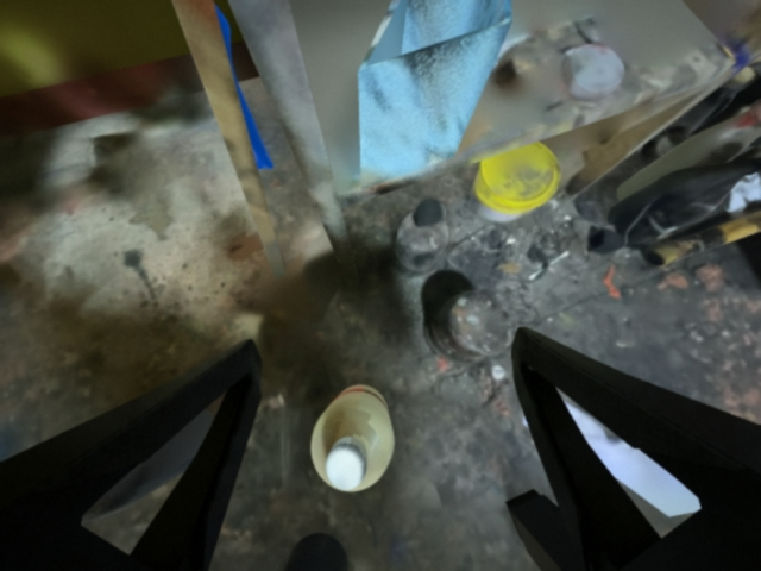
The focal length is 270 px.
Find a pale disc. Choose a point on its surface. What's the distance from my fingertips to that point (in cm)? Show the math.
Where the fingertips would meet: pixel (382, 349), depth ≈ 9.8 cm
Pale disc: pixel (585, 75), depth ≈ 19.1 cm
Ahead = object depth - fingertip depth = 19.1 - 9.8 = 9.3 cm
Right of the fingertips ≈ 14.6 cm
Down from the fingertips ≈ -17.4 cm
Straight-line distance = √(ahead² + right² + down²) = √(9.3² + 14.6² + (-17.4)²) = 24.5 cm
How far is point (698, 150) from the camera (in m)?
0.307
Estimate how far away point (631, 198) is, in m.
0.364
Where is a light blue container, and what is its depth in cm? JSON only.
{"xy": [433, 113], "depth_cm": 13.5}
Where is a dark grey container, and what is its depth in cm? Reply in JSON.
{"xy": [479, 319], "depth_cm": 28.6}
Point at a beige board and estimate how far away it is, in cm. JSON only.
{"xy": [219, 77], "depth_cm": 12.1}
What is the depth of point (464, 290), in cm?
36.5
